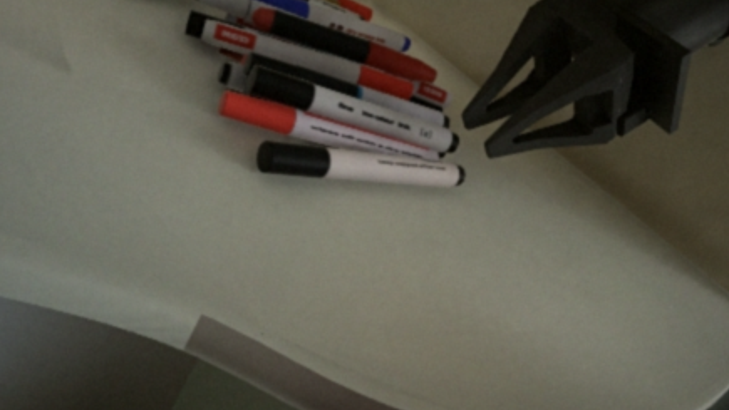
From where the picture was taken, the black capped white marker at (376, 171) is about 31.8 centimeters away.
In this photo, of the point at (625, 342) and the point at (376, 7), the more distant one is the point at (376, 7).
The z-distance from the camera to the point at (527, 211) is 39.7 centimeters.
